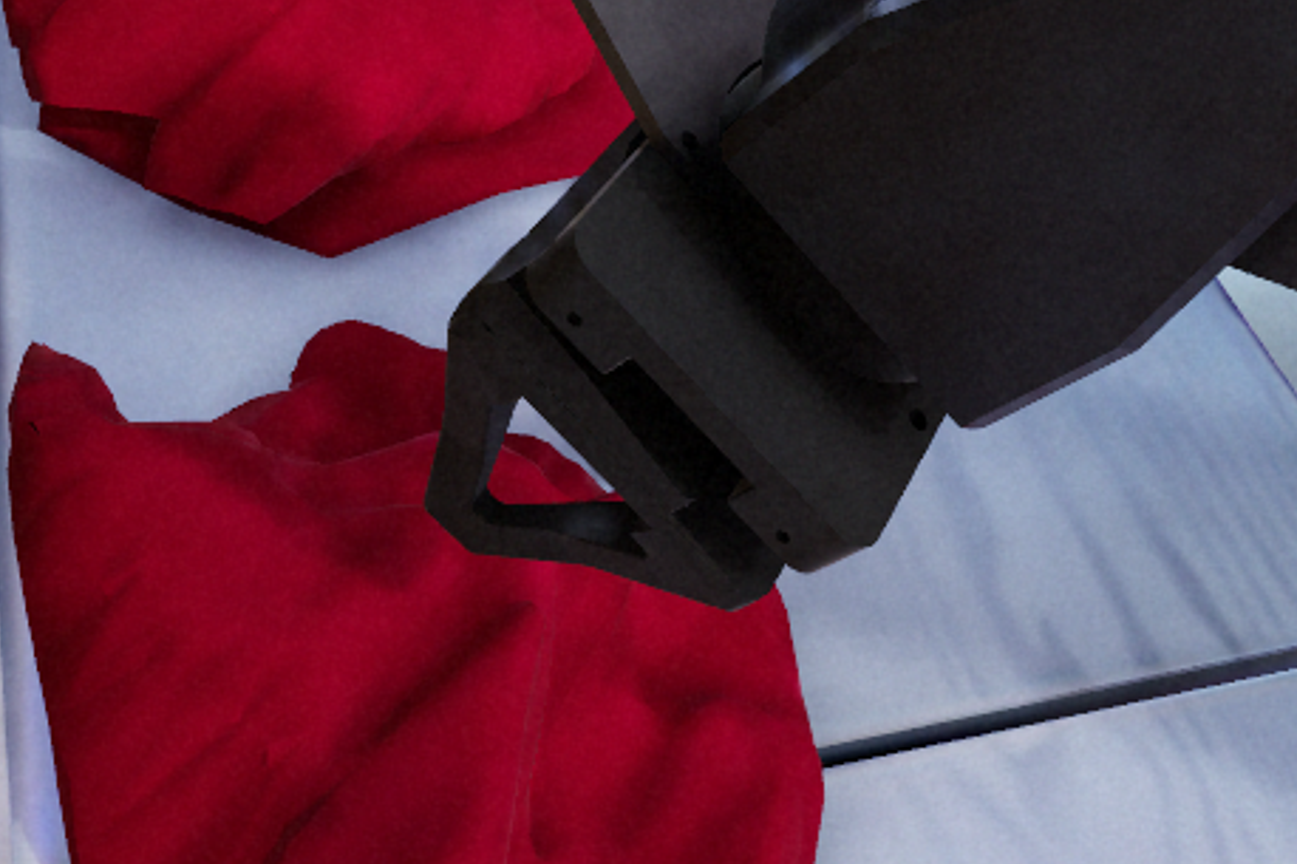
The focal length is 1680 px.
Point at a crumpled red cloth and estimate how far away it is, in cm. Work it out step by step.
Pixel: (573, 822)
Edge pixels: (68, 844), (809, 725)
Size in the image = sqrt((809 - 68)^2 + (844 - 725)^2) = 750 px
True size: about 16.7 cm
Distance = focal length * true size / size in the image = 1680 * 16.7 / 750 = 37.4 cm
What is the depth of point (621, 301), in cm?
23.6
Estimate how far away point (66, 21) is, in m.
0.506
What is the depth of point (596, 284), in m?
0.235
